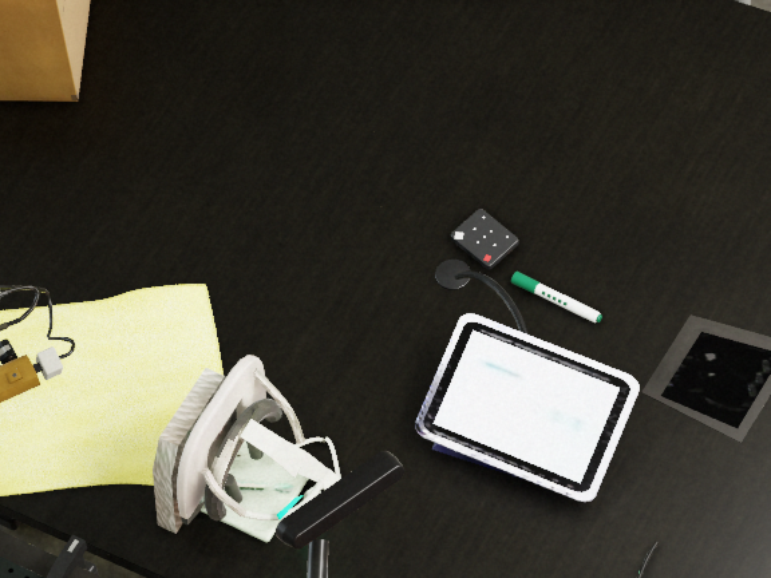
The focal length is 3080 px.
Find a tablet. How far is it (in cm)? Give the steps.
Location: (536, 392)
Edges: (436, 374), (616, 445)
Apparent size = sqrt((616 - 436)^2 + (445 - 374)^2) = 193 px
Actual size: about 27.4 cm
Distance from the camera = focal length * actual size / apparent size = 3080 * 27.4 / 193 = 437.3 cm
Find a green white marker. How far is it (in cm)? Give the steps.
Location: (538, 291)
Edges: (536, 287), (600, 319)
Apparent size = sqrt((600 - 536)^2 + (319 - 287)^2) = 72 px
Actual size: about 10.5 cm
Distance from the camera = focal length * actual size / apparent size = 3080 * 10.5 / 72 = 449.2 cm
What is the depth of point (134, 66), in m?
4.74
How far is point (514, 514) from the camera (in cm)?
427.6
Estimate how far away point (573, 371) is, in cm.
428.4
